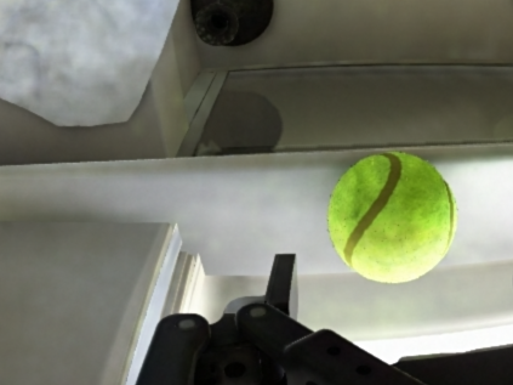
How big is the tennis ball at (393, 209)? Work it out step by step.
True size: about 6.0 cm
Opposite edges: (370, 279), (412, 155)
Size in the image = sqrt((412 - 370)^2 + (279 - 155)^2) = 131 px
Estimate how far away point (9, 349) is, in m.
0.17
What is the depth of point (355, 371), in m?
0.08
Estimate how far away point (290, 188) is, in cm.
24.0
